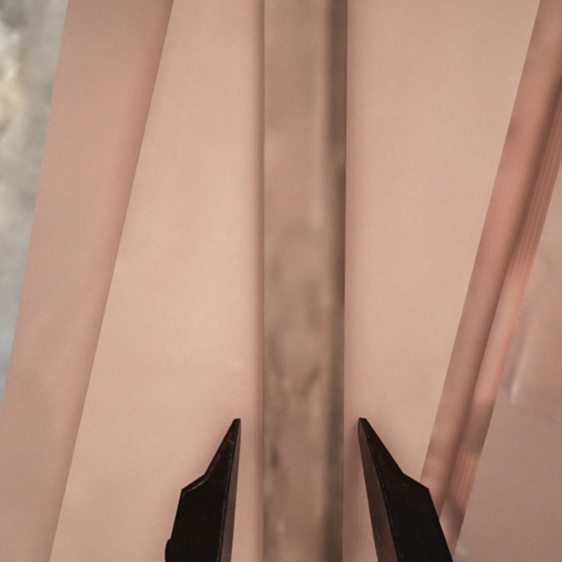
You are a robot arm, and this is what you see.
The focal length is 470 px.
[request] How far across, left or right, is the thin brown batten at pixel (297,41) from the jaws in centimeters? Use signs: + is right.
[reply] -0.1
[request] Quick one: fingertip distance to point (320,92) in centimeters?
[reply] 10.4
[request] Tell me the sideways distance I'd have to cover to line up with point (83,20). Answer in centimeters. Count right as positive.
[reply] -7.9
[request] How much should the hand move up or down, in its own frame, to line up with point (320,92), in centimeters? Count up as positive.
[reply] 9.7
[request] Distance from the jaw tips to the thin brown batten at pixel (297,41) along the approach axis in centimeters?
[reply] 4.2
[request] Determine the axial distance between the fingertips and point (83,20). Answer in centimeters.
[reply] 8.2
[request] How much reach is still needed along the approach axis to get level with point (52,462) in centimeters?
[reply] 1.4
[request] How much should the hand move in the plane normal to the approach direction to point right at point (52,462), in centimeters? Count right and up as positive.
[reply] (-9.3, -3.3)
